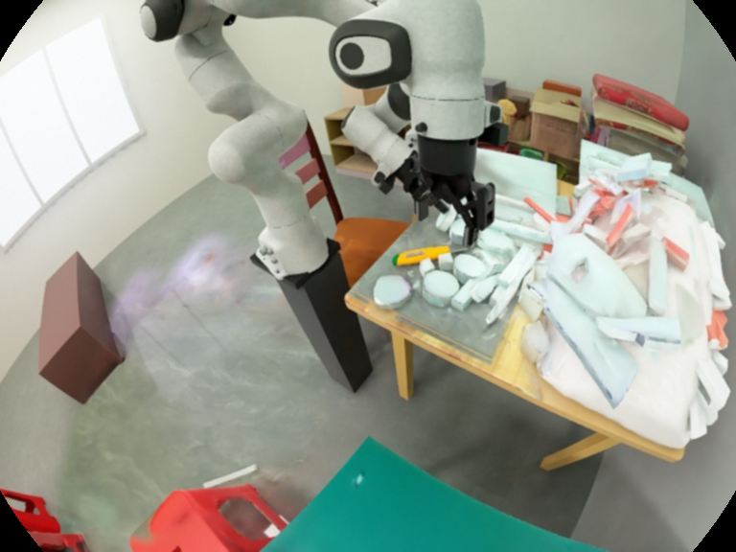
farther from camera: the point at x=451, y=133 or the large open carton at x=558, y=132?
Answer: the large open carton at x=558, y=132
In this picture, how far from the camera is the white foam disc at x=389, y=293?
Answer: approximately 630 millimetres
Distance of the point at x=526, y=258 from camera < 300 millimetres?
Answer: no
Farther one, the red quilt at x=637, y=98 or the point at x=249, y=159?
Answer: the red quilt at x=637, y=98
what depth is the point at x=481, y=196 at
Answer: approximately 324 millimetres
